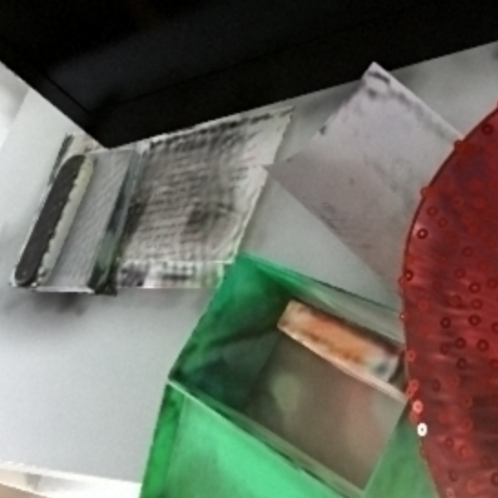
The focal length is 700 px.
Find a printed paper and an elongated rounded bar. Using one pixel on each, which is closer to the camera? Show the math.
Printed paper: pixel (225, 163), depth ≈ 54.8 cm
Elongated rounded bar: pixel (64, 186), depth ≈ 62.9 cm
Depths: 54.8 < 62.9
Answer: printed paper
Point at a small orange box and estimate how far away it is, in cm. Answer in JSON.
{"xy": [356, 358], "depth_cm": 30.6}
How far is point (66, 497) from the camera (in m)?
0.758
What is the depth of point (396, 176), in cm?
41.7
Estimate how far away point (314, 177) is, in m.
0.452
